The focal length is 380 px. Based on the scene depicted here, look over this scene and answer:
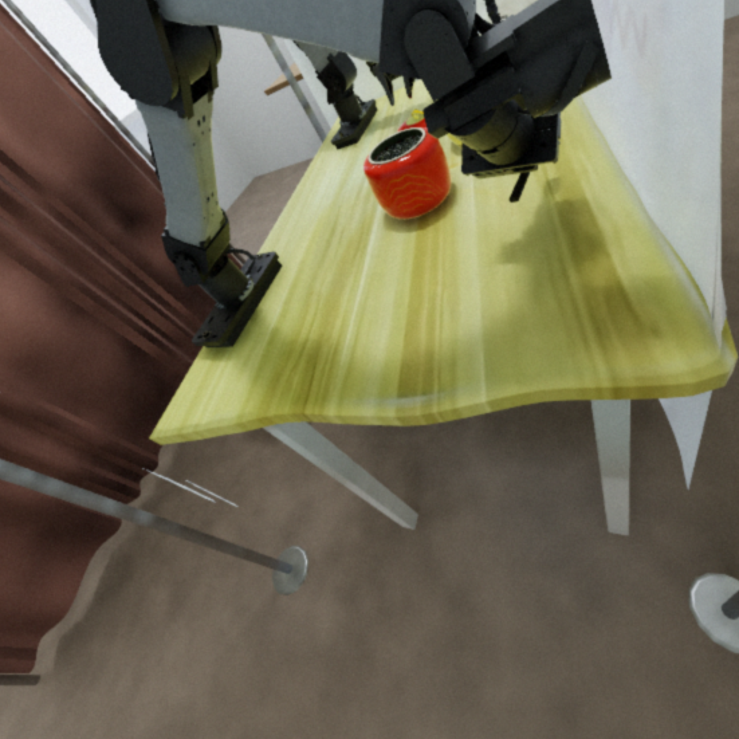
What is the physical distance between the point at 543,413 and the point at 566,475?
17.3 cm

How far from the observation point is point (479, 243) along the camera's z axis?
0.479m

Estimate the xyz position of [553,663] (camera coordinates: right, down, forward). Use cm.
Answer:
(36.6, 56.2, 83.3)

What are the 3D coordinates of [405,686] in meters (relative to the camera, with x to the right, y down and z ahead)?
(0.084, 0.661, 0.934)

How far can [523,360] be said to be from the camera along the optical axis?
1.190 feet

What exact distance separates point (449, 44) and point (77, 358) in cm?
157.0

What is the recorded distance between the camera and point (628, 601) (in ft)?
2.686

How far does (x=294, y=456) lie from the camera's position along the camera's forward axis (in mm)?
1419

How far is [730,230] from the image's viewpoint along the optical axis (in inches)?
42.94

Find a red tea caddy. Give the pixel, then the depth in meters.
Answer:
(413, 176), 0.515 meters

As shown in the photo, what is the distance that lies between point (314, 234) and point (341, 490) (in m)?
0.833

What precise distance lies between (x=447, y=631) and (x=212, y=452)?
107.7 cm

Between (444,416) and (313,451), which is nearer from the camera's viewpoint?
(444,416)

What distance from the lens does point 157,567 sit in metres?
1.435

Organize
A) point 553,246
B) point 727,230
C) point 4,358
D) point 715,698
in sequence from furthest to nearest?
point 4,358 > point 727,230 > point 715,698 > point 553,246

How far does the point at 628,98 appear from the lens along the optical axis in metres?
0.357

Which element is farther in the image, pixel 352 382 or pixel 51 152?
pixel 51 152

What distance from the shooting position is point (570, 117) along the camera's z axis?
0.543m
